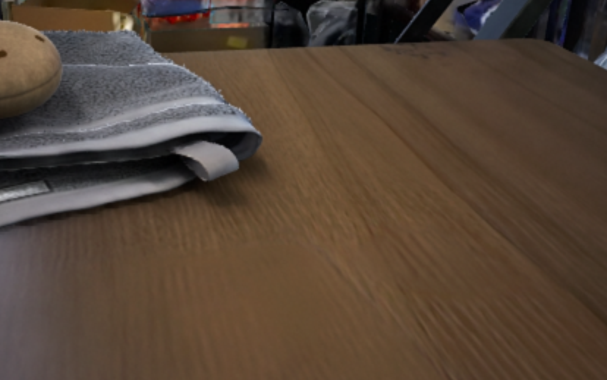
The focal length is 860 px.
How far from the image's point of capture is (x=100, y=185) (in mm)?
330

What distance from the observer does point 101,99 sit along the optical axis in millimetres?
376

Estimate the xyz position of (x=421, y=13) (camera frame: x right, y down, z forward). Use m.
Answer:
(0.076, -0.114, 0.559)

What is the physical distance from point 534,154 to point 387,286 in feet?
0.469

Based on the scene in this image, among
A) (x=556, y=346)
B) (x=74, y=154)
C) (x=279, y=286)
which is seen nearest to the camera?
(x=556, y=346)

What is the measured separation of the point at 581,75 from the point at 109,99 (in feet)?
0.924

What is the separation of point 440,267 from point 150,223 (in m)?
0.106

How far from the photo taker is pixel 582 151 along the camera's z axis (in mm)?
395

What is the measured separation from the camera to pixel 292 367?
0.776 ft

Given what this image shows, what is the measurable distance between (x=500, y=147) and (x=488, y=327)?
0.154 meters

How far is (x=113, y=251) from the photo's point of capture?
29.3 cm

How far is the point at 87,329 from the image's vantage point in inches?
9.82

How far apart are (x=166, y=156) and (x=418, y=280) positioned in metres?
0.126

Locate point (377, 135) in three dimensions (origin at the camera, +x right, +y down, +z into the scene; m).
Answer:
(0.035, -0.025, 0.404)

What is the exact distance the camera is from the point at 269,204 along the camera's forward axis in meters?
0.331

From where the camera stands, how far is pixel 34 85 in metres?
0.333

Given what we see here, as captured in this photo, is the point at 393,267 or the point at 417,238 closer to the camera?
the point at 393,267

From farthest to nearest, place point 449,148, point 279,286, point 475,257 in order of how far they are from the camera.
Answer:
point 449,148
point 475,257
point 279,286

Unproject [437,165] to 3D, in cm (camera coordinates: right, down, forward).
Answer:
(5.8, -1.1, 37.4)

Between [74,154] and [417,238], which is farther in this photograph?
[74,154]

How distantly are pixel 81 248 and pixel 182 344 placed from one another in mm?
69

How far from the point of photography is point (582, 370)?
24.1 centimetres

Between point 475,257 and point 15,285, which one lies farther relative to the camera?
point 475,257
